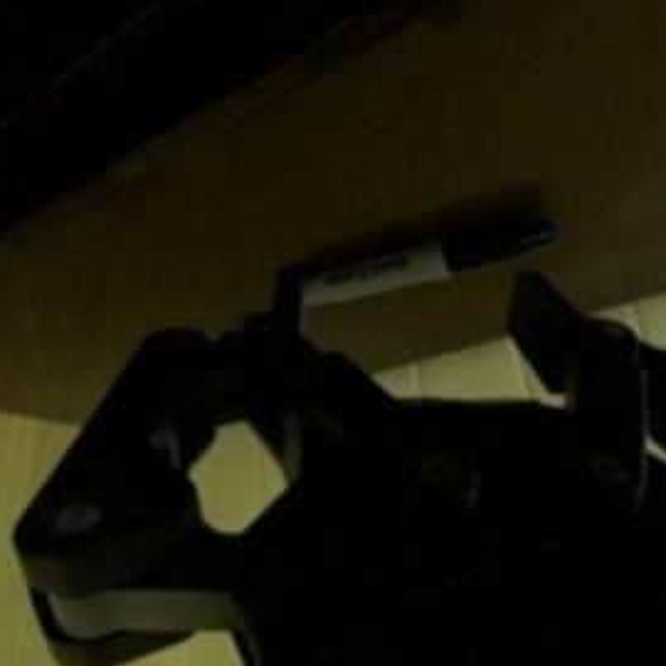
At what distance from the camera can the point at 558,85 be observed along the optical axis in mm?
178

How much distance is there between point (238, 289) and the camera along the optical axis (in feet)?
0.95

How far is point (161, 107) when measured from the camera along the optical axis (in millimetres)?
319

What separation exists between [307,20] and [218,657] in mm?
479

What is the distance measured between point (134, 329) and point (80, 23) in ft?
0.84

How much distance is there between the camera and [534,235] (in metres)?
0.24

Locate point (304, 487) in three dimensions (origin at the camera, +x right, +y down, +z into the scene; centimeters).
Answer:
(-0.4, 2.3, 8.3)

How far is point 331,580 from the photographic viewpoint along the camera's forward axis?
0.227 feet

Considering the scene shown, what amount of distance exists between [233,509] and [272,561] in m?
0.46

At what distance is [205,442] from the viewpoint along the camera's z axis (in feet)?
0.40

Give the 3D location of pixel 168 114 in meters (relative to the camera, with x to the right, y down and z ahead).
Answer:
(-0.101, -0.137, 0.325)

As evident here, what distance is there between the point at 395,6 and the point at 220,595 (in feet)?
0.52

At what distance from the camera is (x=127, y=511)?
0.244 feet

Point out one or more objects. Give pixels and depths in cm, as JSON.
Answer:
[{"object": "marker pen", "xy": [376, 279], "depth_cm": 26.2}]

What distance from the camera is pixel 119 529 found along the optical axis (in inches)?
2.84
